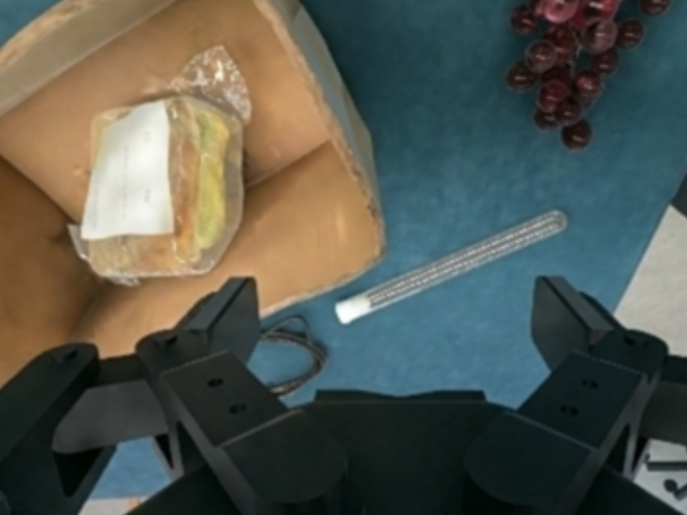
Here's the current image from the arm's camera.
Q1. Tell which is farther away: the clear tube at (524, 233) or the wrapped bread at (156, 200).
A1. The clear tube lies farther out.

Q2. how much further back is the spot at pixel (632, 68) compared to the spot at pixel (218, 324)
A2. My estimate is 0.199 meters.

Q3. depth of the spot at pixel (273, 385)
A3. Roughly 0.491 meters.

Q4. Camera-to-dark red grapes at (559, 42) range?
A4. About 0.279 meters from the camera.

